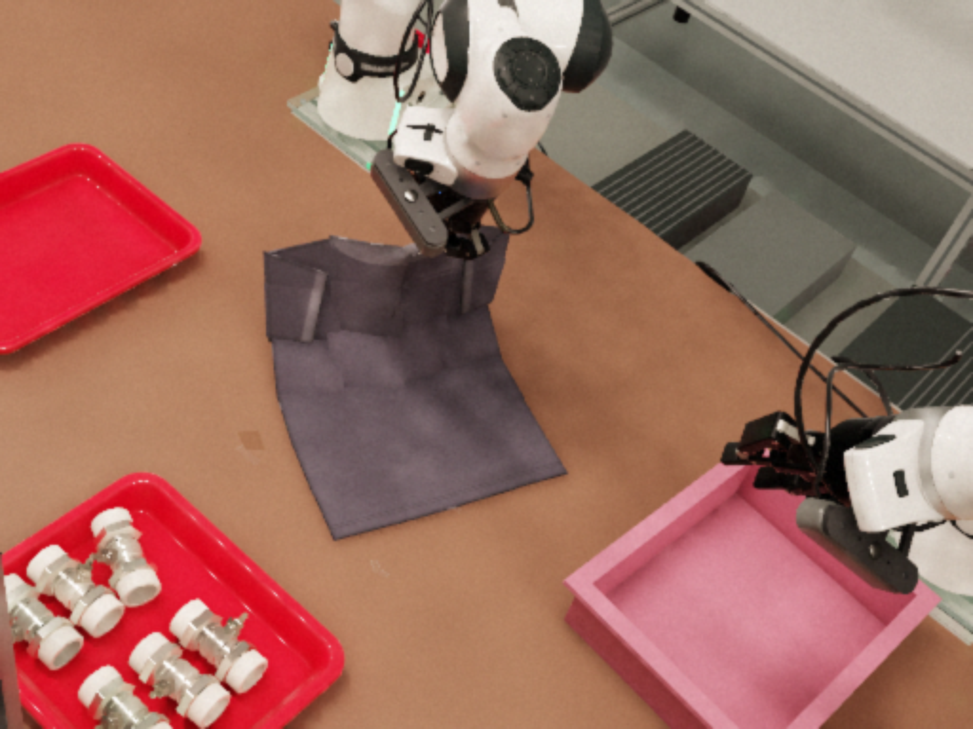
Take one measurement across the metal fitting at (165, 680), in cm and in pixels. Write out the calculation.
True size ≈ 4.8 cm
Opposite edges: (150, 698), (182, 660)
Apparent size = √((182 - 150)² + (698 - 660)²) = 50 px
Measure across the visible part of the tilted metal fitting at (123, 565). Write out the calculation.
True size ≈ 9.0 cm
Opposite edges: (107, 526), (141, 605)
Apparent size = √((141 - 107)² + (605 - 526)²) = 86 px
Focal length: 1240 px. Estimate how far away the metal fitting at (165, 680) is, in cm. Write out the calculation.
Distance from the camera = focal length × true size / apparent size = 1240 × 4.8 / 50 = 119.0 cm
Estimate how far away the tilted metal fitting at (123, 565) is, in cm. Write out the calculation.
Distance from the camera = focal length × true size / apparent size = 1240 × 9.0 / 86 = 129.8 cm
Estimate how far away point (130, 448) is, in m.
1.428
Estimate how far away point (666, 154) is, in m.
2.580
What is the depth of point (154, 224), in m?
1.663
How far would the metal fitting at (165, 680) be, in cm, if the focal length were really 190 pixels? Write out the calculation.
Distance from the camera = focal length × true size / apparent size = 190 × 4.8 / 50 = 18.2 cm
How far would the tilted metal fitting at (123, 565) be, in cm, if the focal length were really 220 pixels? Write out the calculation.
Distance from the camera = focal length × true size / apparent size = 220 × 9.0 / 86 = 23.0 cm
